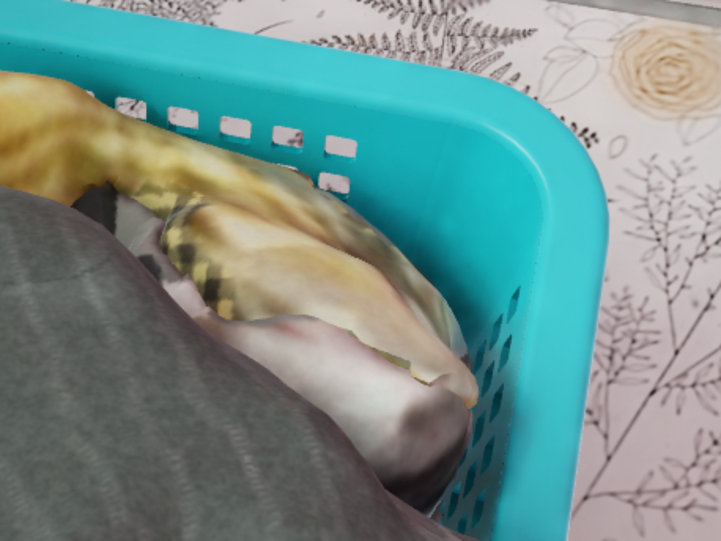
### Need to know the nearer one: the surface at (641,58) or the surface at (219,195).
the surface at (219,195)

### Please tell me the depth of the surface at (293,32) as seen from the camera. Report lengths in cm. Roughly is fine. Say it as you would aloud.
fifty-six centimetres

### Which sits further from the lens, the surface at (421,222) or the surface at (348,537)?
the surface at (421,222)

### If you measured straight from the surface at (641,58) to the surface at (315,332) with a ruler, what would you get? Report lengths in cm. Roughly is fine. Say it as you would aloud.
twenty-four centimetres

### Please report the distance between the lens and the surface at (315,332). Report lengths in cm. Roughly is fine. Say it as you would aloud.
thirty-six centimetres

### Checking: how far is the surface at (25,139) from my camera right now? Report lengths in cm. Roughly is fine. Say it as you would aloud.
forty centimetres

